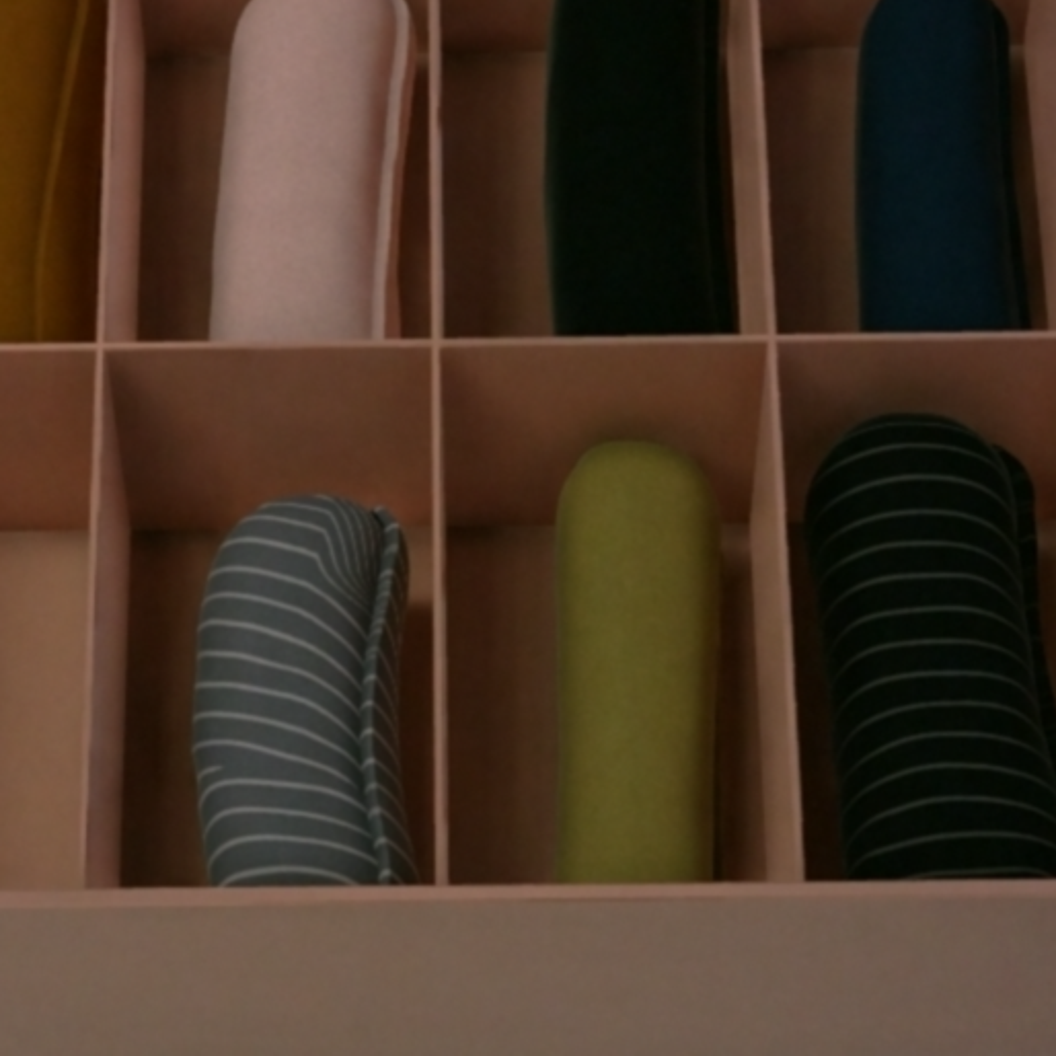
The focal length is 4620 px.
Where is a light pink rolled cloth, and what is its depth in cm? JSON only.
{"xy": [325, 111], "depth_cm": 88.3}
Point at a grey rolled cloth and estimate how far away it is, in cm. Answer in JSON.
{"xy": [307, 728], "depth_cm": 80.6}
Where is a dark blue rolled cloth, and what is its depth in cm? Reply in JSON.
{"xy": [931, 79], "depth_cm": 88.4}
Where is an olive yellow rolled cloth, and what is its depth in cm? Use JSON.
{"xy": [648, 555], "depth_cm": 82.8}
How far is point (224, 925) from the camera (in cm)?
76.4
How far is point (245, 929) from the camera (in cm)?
76.6
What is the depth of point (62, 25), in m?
0.894
